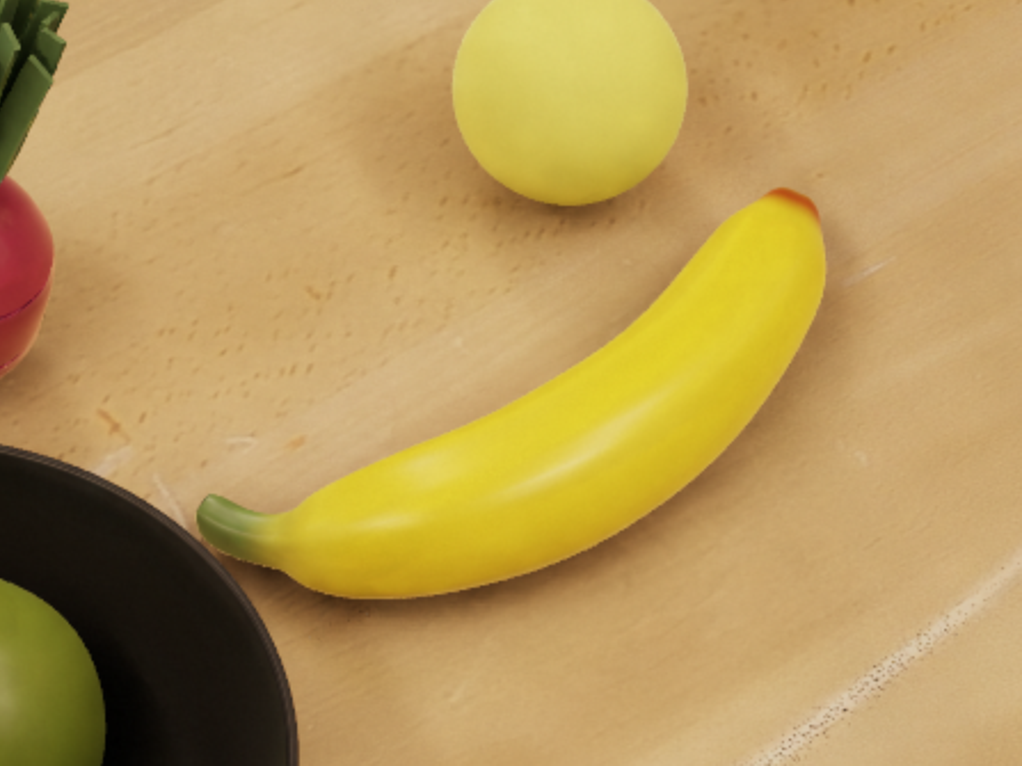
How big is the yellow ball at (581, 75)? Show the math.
True size ≈ 5.9 cm
Edge pixels: (487, 171), (653, 4)
Size in the image = √((653 - 487)² + (171 - 4)²) = 235 px
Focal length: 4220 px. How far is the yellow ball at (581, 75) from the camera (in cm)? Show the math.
Distance from the camera = focal length · true size / size in the image = 4220 · 5.9 / 235 = 105.9 cm
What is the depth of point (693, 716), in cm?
95.8
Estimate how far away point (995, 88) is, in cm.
111.0
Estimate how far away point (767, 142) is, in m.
1.093
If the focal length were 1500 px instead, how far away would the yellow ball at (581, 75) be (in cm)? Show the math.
Distance from the camera = focal length · true size / size in the image = 1500 · 5.9 / 235 = 37.7 cm
